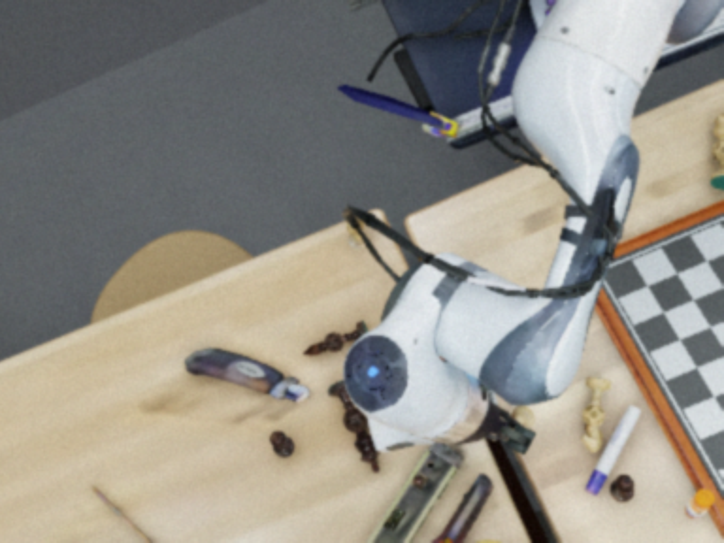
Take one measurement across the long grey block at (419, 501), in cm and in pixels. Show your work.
True size: about 4.5 cm
Edge pixels: (400, 489), (431, 509)
Size in the image = sqrt((431 - 400)^2 + (509 - 489)^2) = 37 px
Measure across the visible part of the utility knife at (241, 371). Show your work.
True size: about 17.0 cm
Edge pixels: (189, 356), (308, 391)
Size in the image = sqrt((308 - 189)^2 + (391 - 356)^2) = 124 px
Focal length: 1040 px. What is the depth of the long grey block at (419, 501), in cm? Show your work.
Distance from the camera = focal length * true size / size in the image = 1040 * 4.5 / 37 = 126.5 cm
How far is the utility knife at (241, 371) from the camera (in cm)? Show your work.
Distance from the camera = focal length * true size / size in the image = 1040 * 17.0 / 124 = 142.6 cm
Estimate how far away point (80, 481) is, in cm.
141.1
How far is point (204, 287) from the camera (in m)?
1.481
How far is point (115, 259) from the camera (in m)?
2.658
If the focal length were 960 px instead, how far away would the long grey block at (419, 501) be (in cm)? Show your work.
Distance from the camera = focal length * true size / size in the image = 960 * 4.5 / 37 = 116.8 cm
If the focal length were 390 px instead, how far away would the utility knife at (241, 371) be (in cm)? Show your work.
Distance from the camera = focal length * true size / size in the image = 390 * 17.0 / 124 = 53.5 cm
